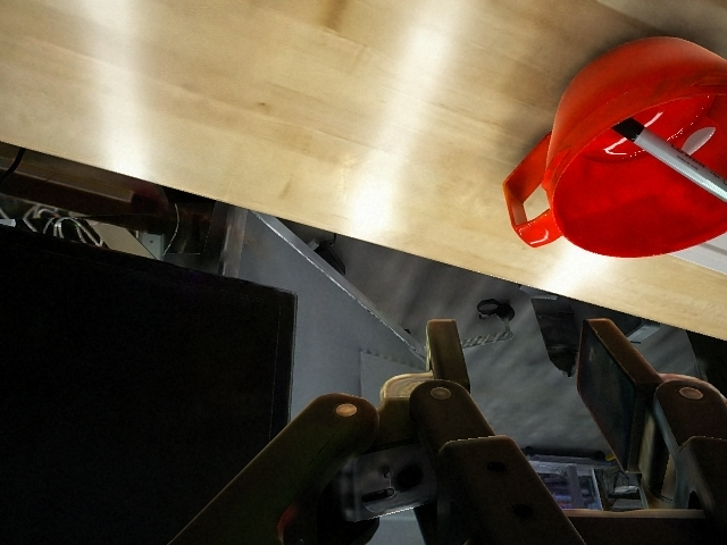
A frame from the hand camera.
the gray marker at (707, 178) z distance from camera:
38 centimetres
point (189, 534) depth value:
8 centimetres
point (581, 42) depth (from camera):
38 centimetres
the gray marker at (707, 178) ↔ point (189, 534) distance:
39 centimetres
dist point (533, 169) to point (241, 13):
22 centimetres
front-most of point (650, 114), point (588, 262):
Point (650, 114)
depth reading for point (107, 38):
38 centimetres
